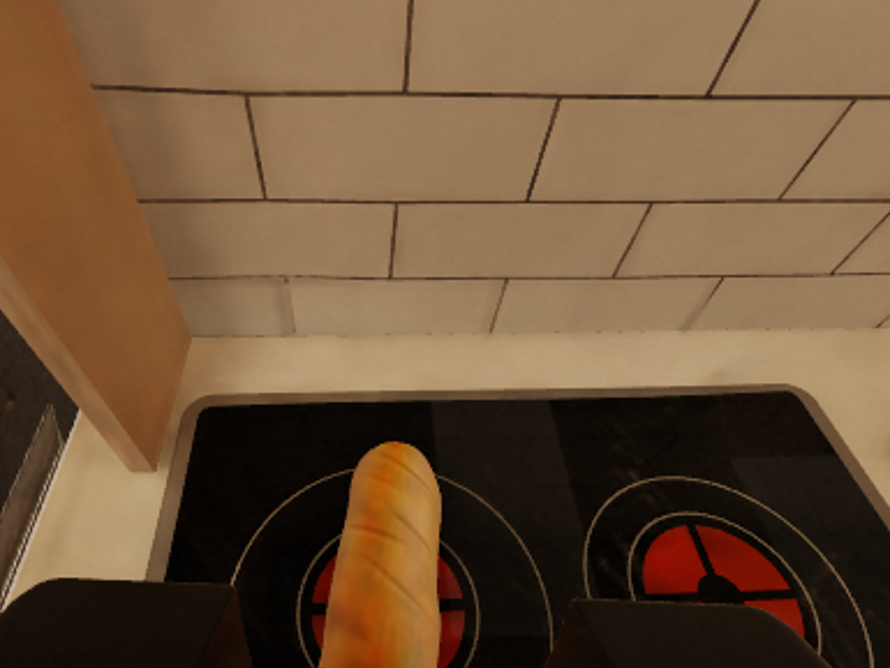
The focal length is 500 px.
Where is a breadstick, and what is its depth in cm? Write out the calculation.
Pixel: (398, 590)
Edges: (335, 562), (436, 575)
Apparent size = √((436 - 335)² + (575 - 562)²) = 102 px
True size ≈ 3.0 cm
Distance = focal length × true size / apparent size = 500 × 3.0 / 102 = 14.7 cm
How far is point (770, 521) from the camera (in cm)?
18.9
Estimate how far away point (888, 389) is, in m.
0.232
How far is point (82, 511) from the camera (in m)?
0.191
